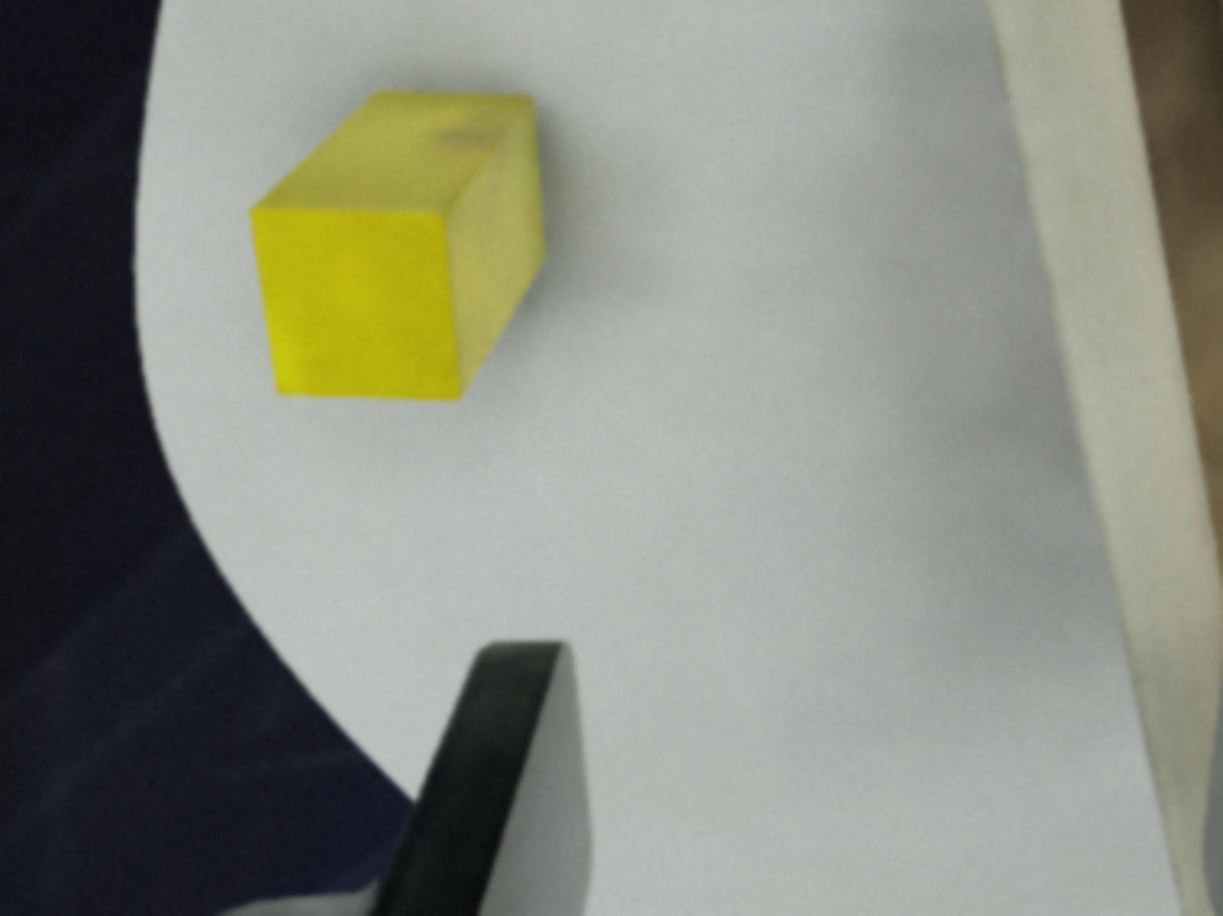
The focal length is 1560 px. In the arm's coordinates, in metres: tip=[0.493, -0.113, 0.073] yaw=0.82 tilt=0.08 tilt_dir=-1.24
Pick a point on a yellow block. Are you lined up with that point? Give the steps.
Yellow block: at (450, 191)
Where the gripper would land: (906, 133)
Error right in the picture ~ -0.066 m
Error up in the picture ~ 0.004 m
Picture right, in the arm's axes = (cos(yaw), sin(yaw)) = (cos(0.82), sin(0.82)) = (0.682, 0.731)
Picture up, in the arm's axes = (-sin(yaw), cos(yaw)) = (-0.731, 0.682)
Move = error right * picture right + error up * picture up = -0.066 * (0.682, 0.731) + 0.004 * (-0.731, 0.682) = (-0.048, -0.046) m
Goal = tip + move = (0.493, -0.113) + (-0.048, -0.046) = (0.445, -0.159) m
Distance to move = sqrt((-0.048)**2 + (-0.046)**2) = 0.066 m
Lined up (within 0.02 m)? 0.066 >= 0.02, so no
